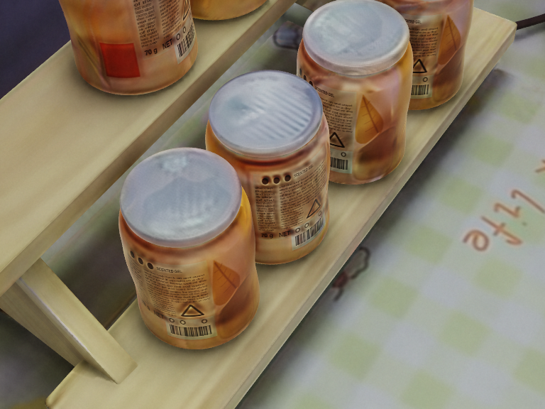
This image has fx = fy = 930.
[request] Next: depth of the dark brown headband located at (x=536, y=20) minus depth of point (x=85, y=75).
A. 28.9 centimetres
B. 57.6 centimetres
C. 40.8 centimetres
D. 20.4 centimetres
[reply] D
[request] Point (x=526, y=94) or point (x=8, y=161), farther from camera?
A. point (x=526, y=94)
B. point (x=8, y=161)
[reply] A
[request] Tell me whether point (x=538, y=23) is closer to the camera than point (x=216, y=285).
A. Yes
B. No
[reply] B
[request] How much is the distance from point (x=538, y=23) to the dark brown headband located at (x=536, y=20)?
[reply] 0.4 centimetres
